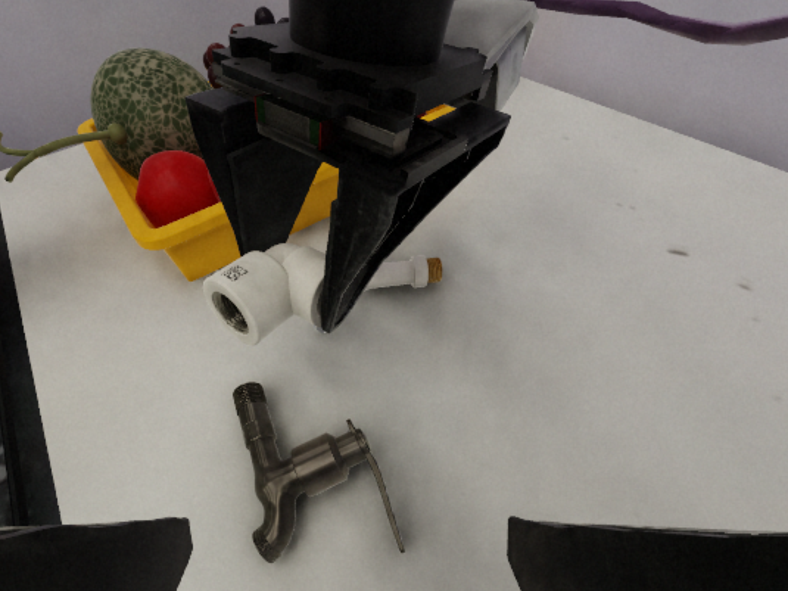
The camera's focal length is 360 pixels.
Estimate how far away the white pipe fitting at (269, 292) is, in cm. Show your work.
Physical size ~ 3.6 cm
Edge pixels: (258, 250), (279, 326)
Apparent size = sqrt((279 - 258)**2 + (326 - 250)**2) = 79 px
Distance from the camera = focal length * physical size / apparent size = 360 * 3.6 / 79 = 16.4 cm
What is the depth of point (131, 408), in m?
0.260
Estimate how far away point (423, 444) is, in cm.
23.3
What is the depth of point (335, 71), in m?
0.110
